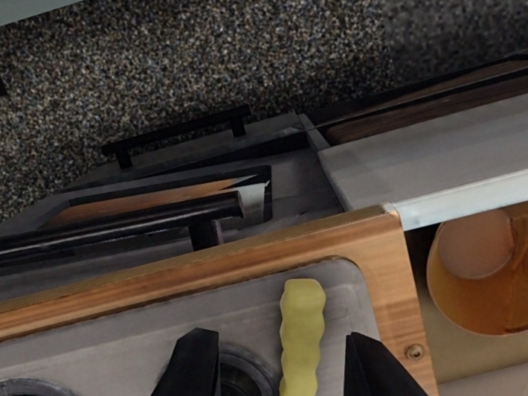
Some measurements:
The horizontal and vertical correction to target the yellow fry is 8 millimeters right and 4 millimeters up.
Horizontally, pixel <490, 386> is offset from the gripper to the right.
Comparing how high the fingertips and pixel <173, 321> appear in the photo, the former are lower.
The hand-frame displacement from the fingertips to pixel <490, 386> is 139 millimeters right, 110 millimeters down and 121 millimeters forward.
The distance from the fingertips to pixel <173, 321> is 53 millimeters.
